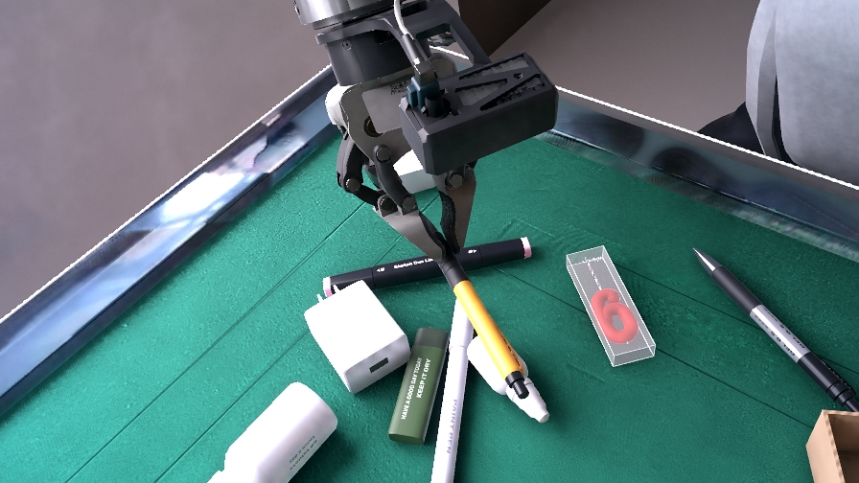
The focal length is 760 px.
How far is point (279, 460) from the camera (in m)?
0.441
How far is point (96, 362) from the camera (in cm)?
55.0
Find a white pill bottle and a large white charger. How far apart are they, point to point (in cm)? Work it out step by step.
White pill bottle: pixel (288, 445), depth ≈ 44.5 cm
Large white charger: pixel (364, 326), depth ≈ 50.1 cm
Gap across the image ≈ 7.4 cm
Depth gap = 50.1 − 44.5 = 5.6 cm
Distance = √(gap across the image² + depth gap²) = √(7.4² + 5.6²) = 9.3 cm
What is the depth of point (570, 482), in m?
0.440
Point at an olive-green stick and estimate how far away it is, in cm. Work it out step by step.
Location: (413, 408)
Opposite edges: (404, 442), (433, 327)
Apparent size = √((433 − 404)² + (442 − 327)²) = 119 px
Physical size ≈ 8.1 cm
Distance from the camera = focal length × physical size ÷ apparent size = 760 × 8.1 ÷ 119 = 51.7 cm
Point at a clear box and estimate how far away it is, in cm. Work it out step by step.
Location: (593, 288)
Opposite edges: (589, 315), (630, 296)
Apparent size = √((630 − 589)² + (315 − 296)²) = 45 px
Physical size ≈ 3.0 cm
Distance from the camera = focal length × physical size ÷ apparent size = 760 × 3.0 ÷ 45 = 50.7 cm
